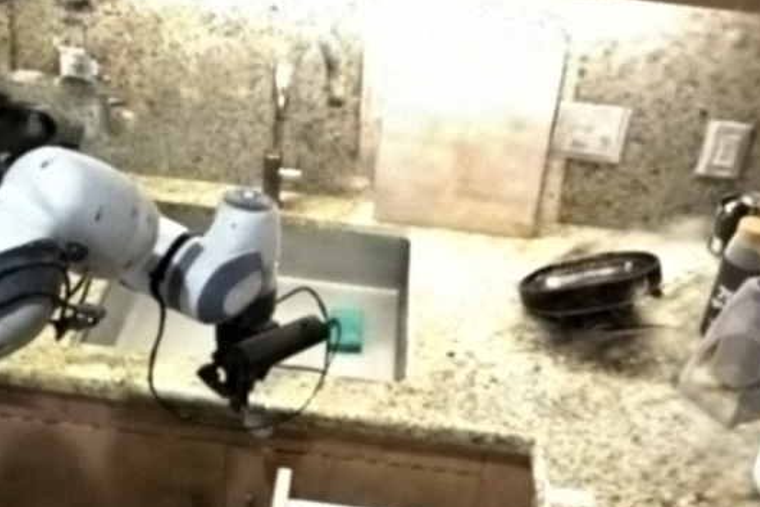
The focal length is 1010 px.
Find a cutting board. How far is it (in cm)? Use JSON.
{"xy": [504, 91], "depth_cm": 186.9}
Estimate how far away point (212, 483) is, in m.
1.625
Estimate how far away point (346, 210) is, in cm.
200.1
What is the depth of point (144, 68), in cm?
194.0
